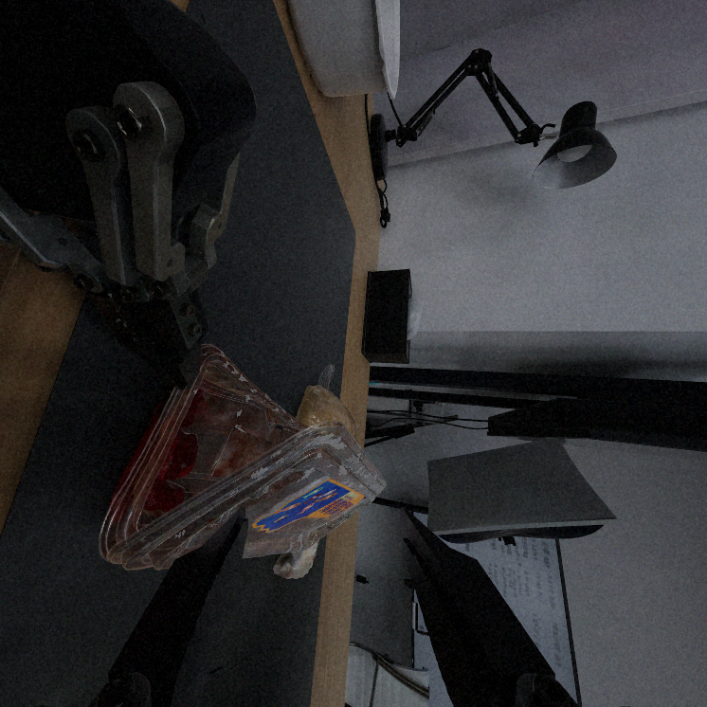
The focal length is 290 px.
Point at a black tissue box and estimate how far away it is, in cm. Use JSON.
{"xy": [388, 334], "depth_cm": 62.4}
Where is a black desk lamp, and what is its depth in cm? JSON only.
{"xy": [377, 138], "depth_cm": 67.4}
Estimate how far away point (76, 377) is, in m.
0.120
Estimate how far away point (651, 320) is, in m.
0.572
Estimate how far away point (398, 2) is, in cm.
39.0
